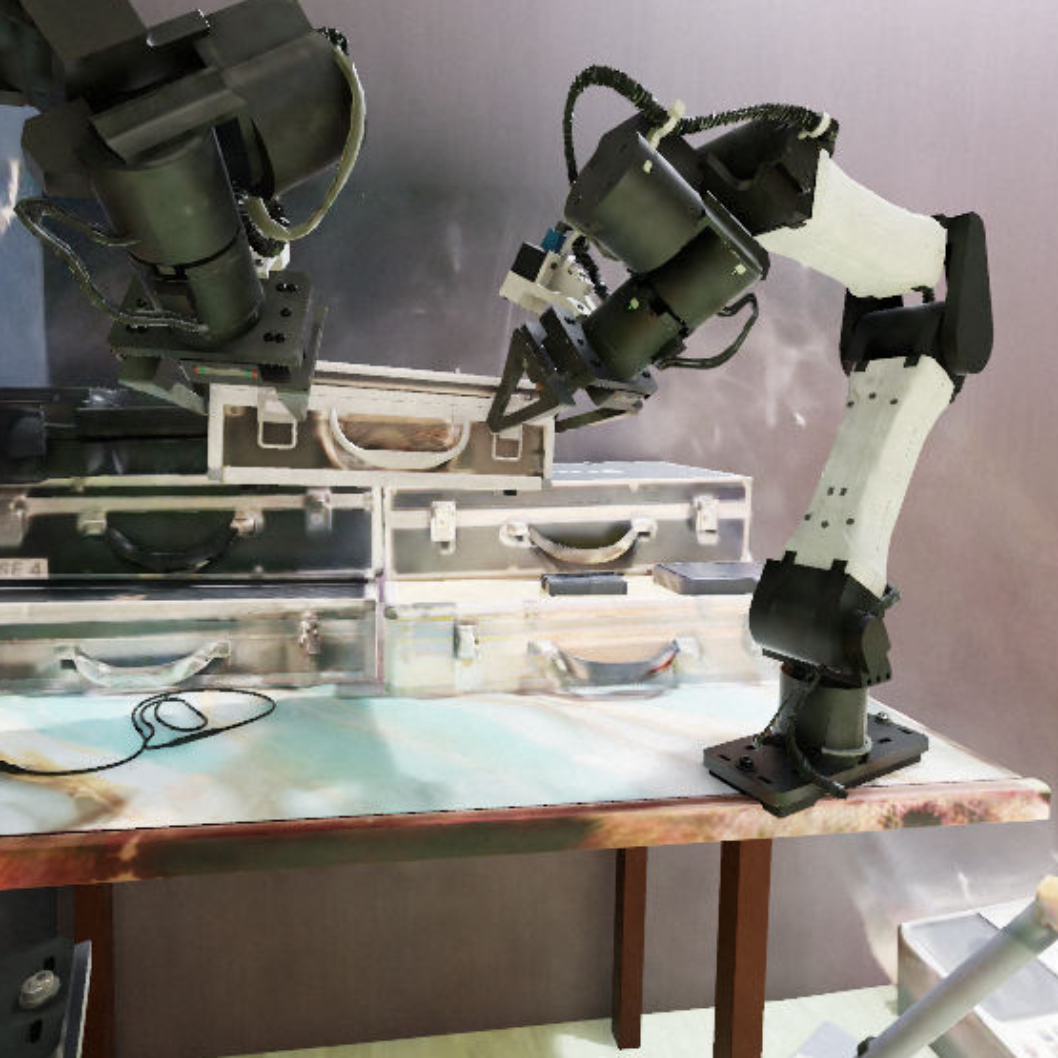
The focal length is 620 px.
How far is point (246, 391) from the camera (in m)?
0.43
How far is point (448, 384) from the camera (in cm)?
47.5
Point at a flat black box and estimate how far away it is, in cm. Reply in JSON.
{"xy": [710, 584], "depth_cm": 68.1}
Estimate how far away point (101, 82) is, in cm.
25.3
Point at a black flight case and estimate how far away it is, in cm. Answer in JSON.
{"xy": [330, 538], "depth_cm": 73.4}
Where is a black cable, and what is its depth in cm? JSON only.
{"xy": [12, 769], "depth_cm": 47.4}
